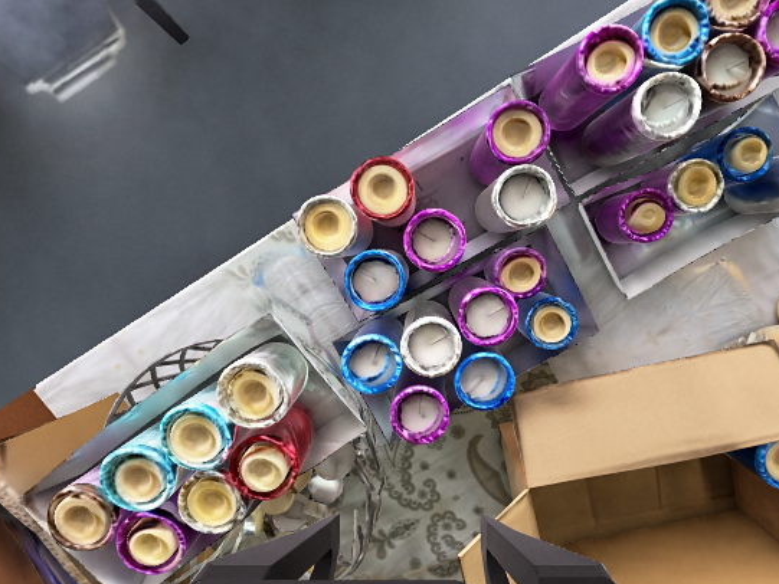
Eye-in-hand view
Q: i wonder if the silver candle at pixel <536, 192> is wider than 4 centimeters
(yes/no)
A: Yes
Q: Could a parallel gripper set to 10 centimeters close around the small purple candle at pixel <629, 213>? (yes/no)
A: Yes
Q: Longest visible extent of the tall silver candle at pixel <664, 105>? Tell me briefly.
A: Probably 11.3 centimeters.
